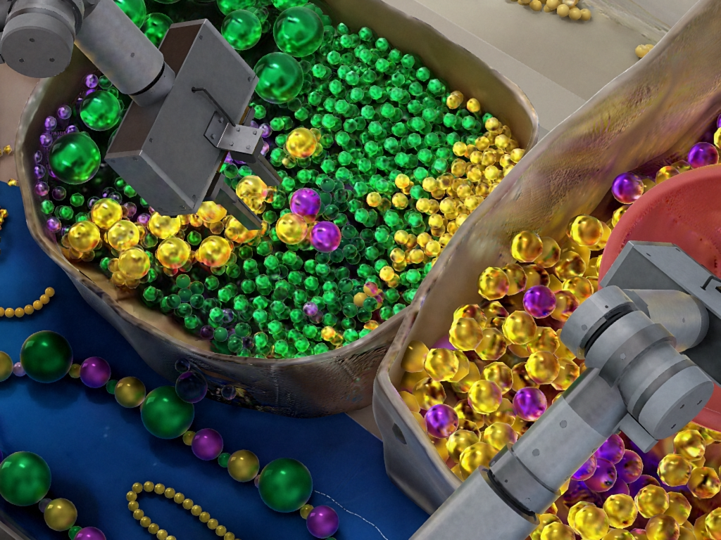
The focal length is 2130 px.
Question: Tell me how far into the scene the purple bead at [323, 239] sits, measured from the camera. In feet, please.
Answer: about 6.5 feet

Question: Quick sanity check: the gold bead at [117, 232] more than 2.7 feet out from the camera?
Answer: yep

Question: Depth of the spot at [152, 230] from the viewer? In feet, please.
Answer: about 6.6 feet

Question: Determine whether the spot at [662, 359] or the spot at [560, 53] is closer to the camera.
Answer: the spot at [662, 359]

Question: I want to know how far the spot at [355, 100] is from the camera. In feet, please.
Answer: about 6.8 feet

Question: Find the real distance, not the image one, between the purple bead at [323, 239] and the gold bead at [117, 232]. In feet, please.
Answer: about 0.6 feet

